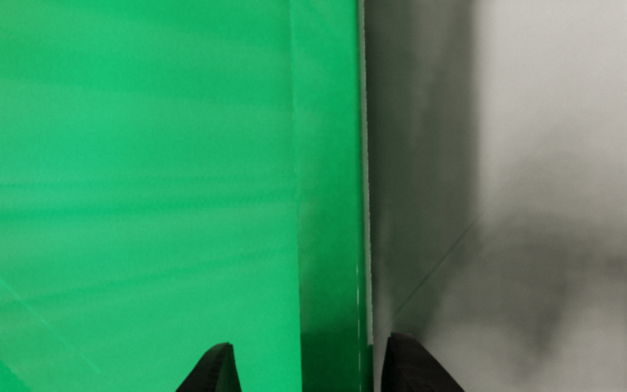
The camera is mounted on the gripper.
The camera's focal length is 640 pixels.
In the gripper's frame, what's the up/down move from the current aim to the point at (392, 198)? Give it in mm. Tell me briefly.
Answer: Go 28 millimeters up.
For the next grasp on the point at (234, 95), shift left or shift right? Tell me briefly.
Answer: Left, no doubt.
How much lateral travel brings the tool tip in line with the point at (392, 198)? Give it in mm. Tell me briefly.
Answer: Close to 15 millimeters to the right.
State the up/down offset of the point at (234, 95) from the gripper's pointing line in the gripper's frame. Give it in mm. Tell me briefly.
Answer: Looks like 45 millimeters up.
How much more forward travel do the fingers need to be level with the point at (234, 95)? Give it in mm. Tell me briefly.
Answer: Looks like 48 millimeters.
